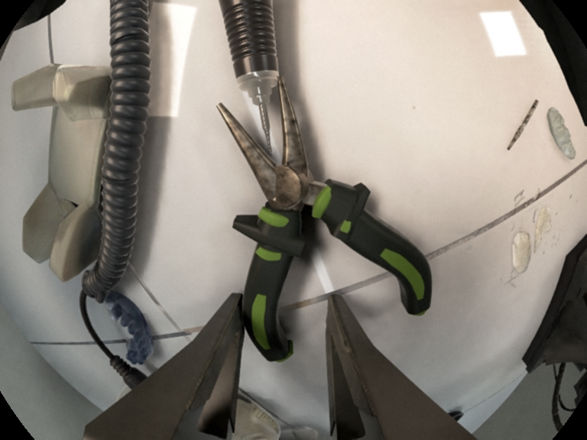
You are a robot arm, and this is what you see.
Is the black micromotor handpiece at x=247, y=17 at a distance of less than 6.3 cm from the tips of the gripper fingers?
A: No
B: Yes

A: No

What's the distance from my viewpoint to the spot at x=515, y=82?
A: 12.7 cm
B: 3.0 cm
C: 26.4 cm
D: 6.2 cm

D: 6.2 cm

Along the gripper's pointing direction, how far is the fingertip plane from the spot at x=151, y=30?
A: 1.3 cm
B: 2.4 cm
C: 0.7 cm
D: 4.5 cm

B: 2.4 cm

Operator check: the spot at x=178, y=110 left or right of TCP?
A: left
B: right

A: left

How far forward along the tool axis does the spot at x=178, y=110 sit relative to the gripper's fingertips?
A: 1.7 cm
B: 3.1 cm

A: 1.7 cm

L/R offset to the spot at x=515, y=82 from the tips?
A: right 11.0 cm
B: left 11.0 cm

A: right 11.0 cm

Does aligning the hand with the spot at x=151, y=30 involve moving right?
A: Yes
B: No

B: No

